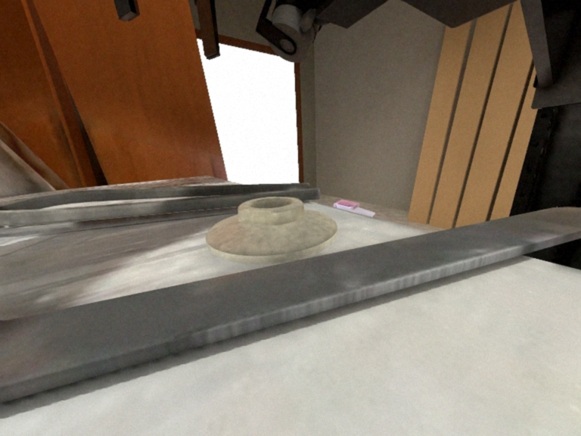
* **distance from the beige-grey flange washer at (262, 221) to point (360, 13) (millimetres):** 489
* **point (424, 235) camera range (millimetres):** 69
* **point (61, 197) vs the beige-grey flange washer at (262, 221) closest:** beige-grey flange washer at (262, 221)
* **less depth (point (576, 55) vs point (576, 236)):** point (576, 236)
